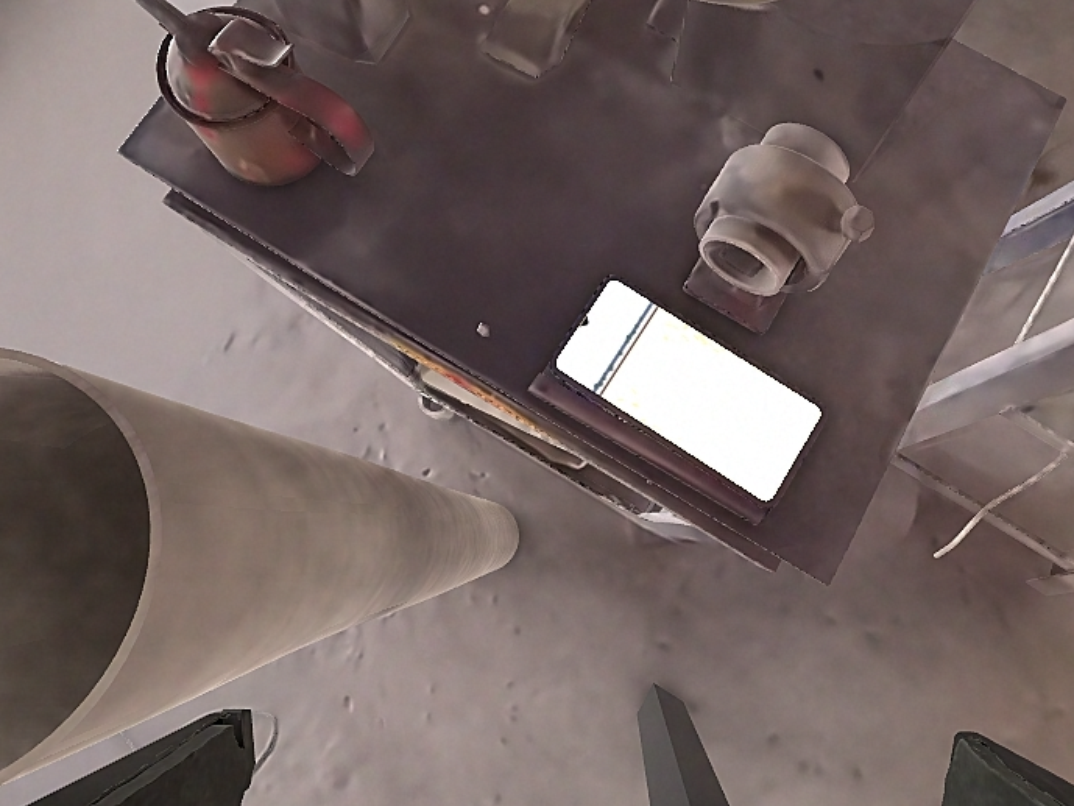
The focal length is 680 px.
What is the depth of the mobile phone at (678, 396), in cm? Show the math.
Real size: about 16.5 cm
Endpoints: (568, 330), (799, 469)
Size in the image = sqrt((799 - 568)^2 + (469 - 330)^2) = 270 px
Distance from the camera = focal length * real size / size in the image = 680 * 16.5 / 270 = 41.6 cm
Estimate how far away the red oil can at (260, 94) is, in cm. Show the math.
Real size: about 7.3 cm
Endpoints: (207, 145), (297, 61)
Size in the image = sqrt((297 - 207)^2 + (145 - 61)^2) = 123 px
Distance from the camera = focal length * real size / size in the image = 680 * 7.3 / 123 = 40.4 cm
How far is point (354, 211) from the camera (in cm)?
44.7
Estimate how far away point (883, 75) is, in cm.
36.9
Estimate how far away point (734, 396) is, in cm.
42.3
